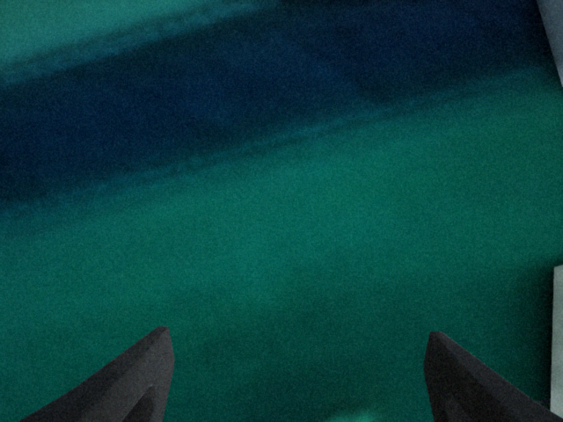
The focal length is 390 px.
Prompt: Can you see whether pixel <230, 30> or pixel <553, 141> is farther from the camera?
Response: Pixel <230, 30>.

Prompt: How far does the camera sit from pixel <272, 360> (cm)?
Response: Approximately 19.4 centimetres.

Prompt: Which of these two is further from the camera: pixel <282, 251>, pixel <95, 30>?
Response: Pixel <95, 30>.

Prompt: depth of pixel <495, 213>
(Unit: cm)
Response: Approximately 19.7 centimetres.

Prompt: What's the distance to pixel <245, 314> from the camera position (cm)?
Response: Approximately 20.1 centimetres.

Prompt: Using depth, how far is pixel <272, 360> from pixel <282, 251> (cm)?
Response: Approximately 5.5 centimetres.

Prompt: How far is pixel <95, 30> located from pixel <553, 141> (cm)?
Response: Approximately 28.9 centimetres.

